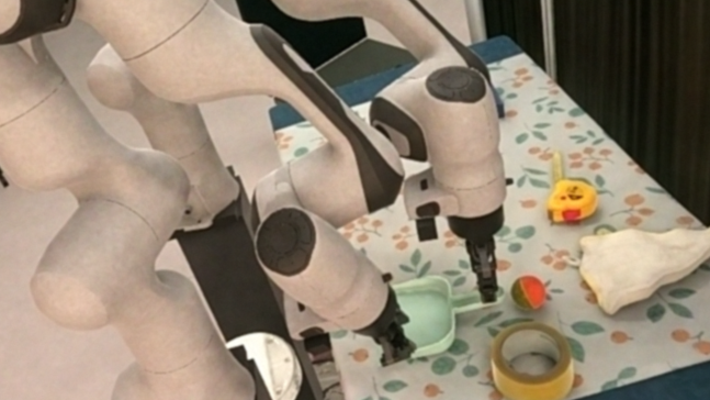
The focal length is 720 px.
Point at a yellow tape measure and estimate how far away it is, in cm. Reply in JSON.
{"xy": [571, 198], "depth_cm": 116.6}
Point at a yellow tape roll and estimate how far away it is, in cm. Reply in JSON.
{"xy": [510, 380], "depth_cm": 91.2}
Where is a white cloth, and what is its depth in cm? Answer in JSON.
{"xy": [628, 259], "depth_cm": 103.7}
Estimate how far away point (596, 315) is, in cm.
101.5
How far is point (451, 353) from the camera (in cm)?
102.3
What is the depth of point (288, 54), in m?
0.74
